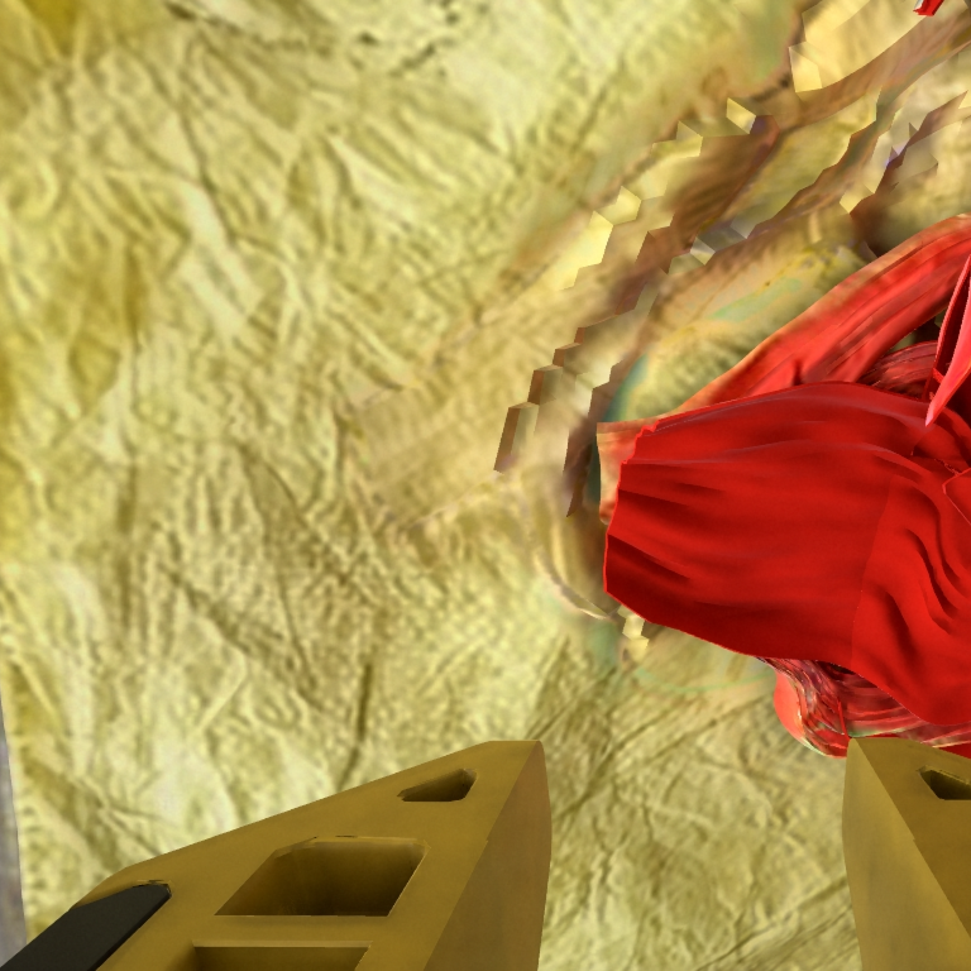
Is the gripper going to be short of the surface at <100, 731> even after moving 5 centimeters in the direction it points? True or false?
True

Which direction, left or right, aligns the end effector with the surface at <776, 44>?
Right

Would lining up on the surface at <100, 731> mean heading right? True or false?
False

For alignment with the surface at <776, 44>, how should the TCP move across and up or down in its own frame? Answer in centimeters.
1.6 centimeters right / 5.5 centimeters up

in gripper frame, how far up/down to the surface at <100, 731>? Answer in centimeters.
7.0 centimeters down

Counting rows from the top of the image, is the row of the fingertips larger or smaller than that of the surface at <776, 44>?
Larger

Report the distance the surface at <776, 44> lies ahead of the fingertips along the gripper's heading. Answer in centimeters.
13.1 centimeters

